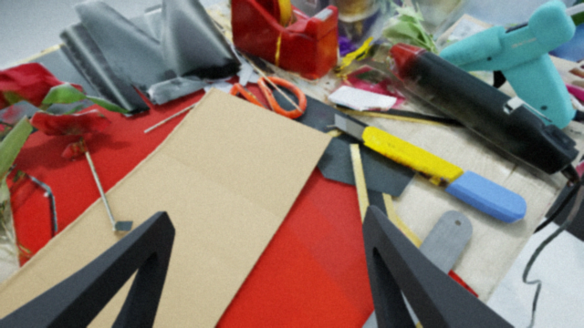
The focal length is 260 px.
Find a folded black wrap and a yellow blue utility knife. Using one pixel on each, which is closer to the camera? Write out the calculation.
Folded black wrap: at (172, 64), depth: about 35.8 cm
Yellow blue utility knife: at (474, 189), depth: about 24.4 cm
Compare the depths: 24.4 < 35.8
Closer to the camera: yellow blue utility knife
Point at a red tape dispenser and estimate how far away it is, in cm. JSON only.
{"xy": [269, 22], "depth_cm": 34.6}
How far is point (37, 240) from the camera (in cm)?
23.3
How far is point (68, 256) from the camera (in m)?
0.221
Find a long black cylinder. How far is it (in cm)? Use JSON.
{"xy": [474, 100], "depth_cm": 28.6}
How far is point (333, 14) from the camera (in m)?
0.327
